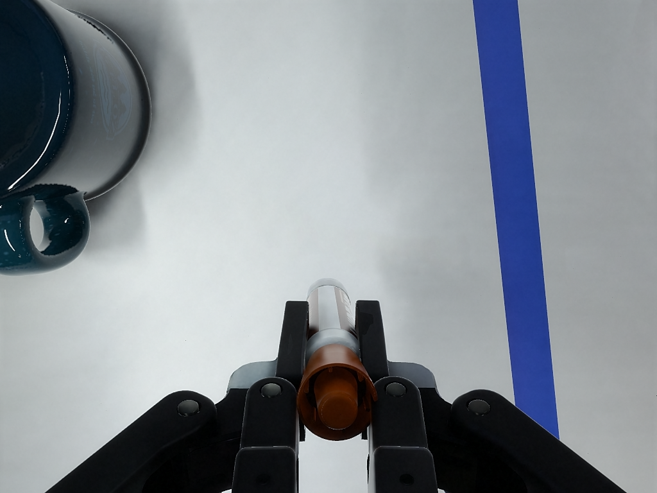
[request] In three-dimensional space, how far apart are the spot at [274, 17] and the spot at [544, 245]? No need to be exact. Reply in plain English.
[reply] In the real scene, the spot at [274, 17] and the spot at [544, 245] are separated by 20 cm, point to point.
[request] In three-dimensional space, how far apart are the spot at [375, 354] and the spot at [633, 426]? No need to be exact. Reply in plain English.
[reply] In the real scene, the spot at [375, 354] and the spot at [633, 426] are separated by 27 cm, point to point.
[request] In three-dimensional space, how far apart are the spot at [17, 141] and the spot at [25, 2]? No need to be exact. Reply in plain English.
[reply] In the real scene, the spot at [17, 141] and the spot at [25, 2] are separated by 5 cm, point to point.
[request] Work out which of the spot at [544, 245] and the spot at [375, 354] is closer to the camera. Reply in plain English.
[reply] The spot at [544, 245] and the spot at [375, 354] differ in depth, and the closer of them is the spot at [375, 354].
